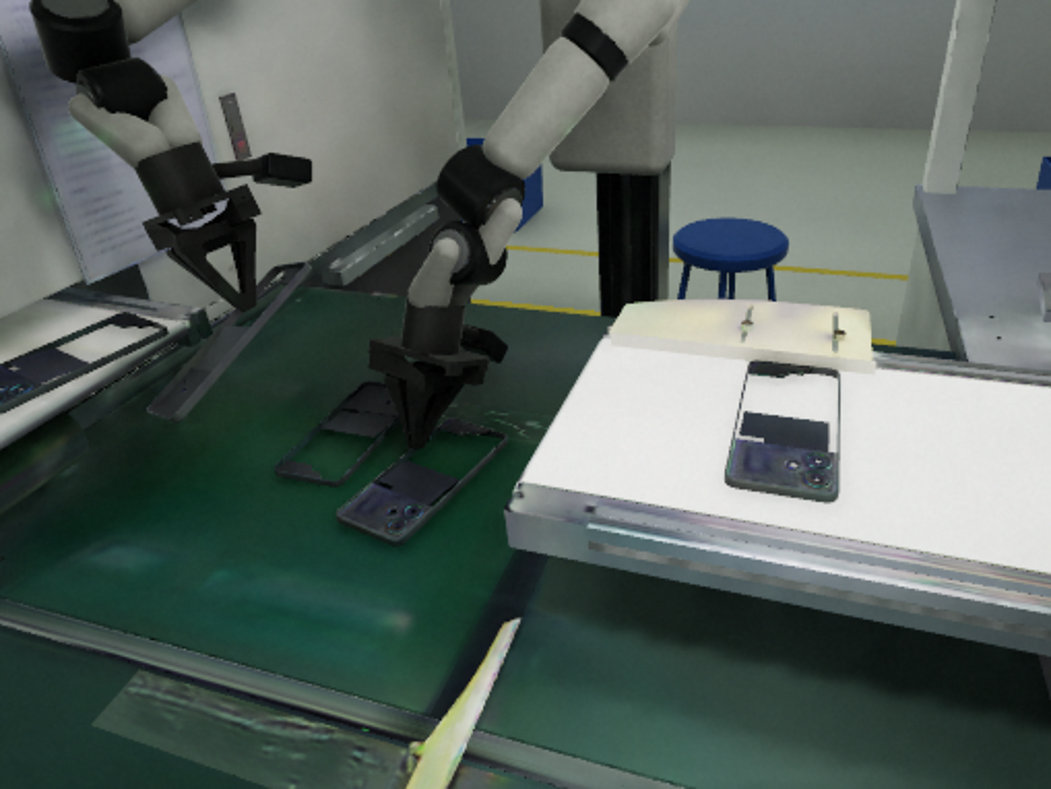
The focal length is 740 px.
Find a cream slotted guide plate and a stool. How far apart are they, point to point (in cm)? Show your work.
Cream slotted guide plate: at (775, 335), depth ~ 66.7 cm
Stool: at (762, 246), depth ~ 194.0 cm
Gap in the image plane ~ 39.5 cm
Depth gap = 194.0 - 66.7 = 127.3 cm
Total distance = sqrt(gap in the image plane**2 + depth gap**2) = sqrt(39.5**2 + 127.3**2) = 133.3 cm
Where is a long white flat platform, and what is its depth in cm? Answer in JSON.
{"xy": [655, 430], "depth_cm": 57.3}
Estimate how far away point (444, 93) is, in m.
1.426
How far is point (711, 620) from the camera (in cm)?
53.8
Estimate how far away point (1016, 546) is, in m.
0.451
